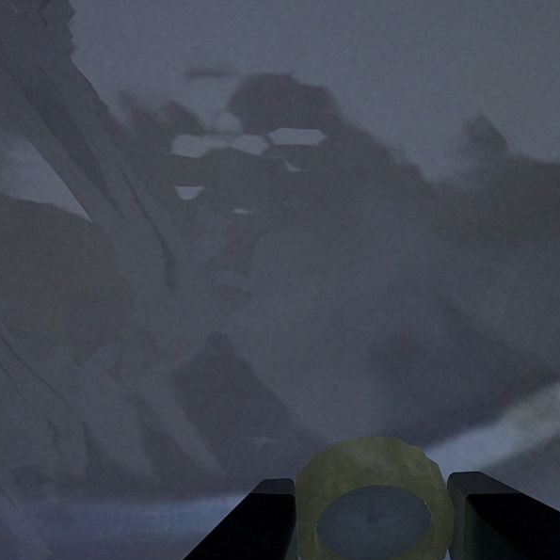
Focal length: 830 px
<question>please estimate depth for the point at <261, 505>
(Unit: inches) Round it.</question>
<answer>Roughly 4 in.</answer>
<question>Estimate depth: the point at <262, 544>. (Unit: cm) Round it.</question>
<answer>Roughly 8 cm.</answer>
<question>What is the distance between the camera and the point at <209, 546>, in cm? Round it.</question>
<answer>Roughly 8 cm.</answer>
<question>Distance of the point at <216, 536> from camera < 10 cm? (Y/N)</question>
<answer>Y.</answer>
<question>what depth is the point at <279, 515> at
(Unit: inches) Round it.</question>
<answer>Roughly 4 in.</answer>
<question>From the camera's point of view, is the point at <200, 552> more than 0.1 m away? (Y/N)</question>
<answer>N.</answer>
